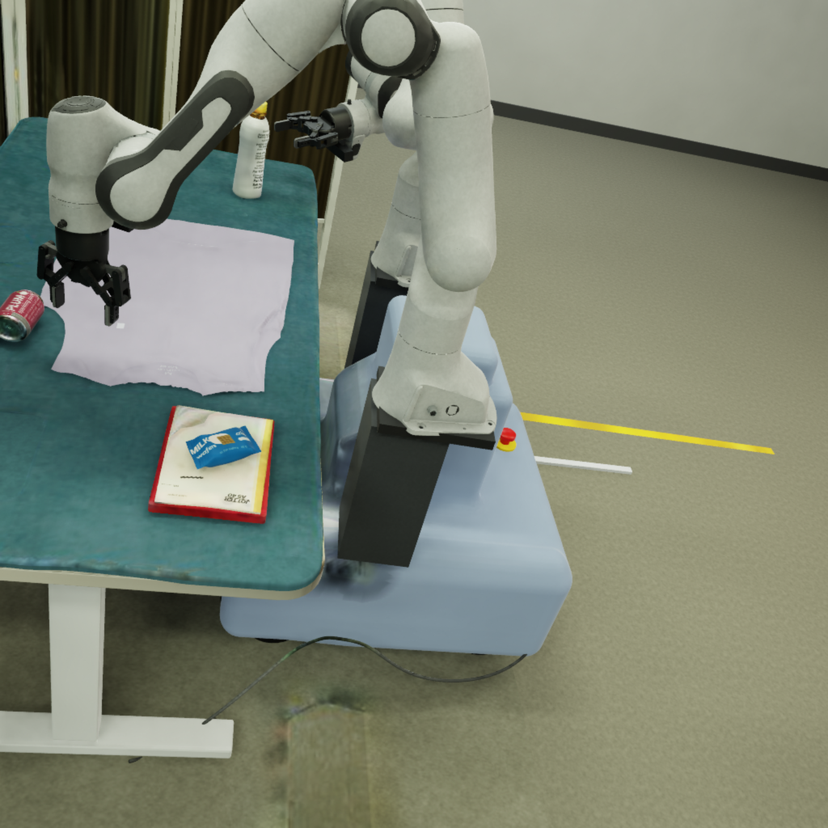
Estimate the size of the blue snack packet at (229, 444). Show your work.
Real size ≈ 10.0 cm
Edges: (190, 455), (253, 439)
Apparent size = √((253 - 190)² + (455 - 439)²) = 65 px
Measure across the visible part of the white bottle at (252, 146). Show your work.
Real size ≈ 19.8 cm
Edges: (246, 198), (257, 112)
Apparent size = √((257 - 246)² + (198 - 112)²) = 87 px
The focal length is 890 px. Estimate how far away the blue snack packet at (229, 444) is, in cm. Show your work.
Depth = focal length · real size / apparent size = 890 · 10.0 / 65 = 136.9 cm
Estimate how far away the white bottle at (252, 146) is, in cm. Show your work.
Depth = focal length · real size / apparent size = 890 · 19.8 / 87 = 202.6 cm
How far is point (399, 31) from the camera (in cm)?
108.8
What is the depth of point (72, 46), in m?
2.242
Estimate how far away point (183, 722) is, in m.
1.726
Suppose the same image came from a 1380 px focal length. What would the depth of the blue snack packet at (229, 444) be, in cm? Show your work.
Depth = focal length · real size / apparent size = 1380 · 10.0 / 65 = 212.3 cm
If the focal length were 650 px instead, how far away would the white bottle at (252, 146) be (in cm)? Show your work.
Depth = focal length · real size / apparent size = 650 · 19.8 / 87 = 147.9 cm
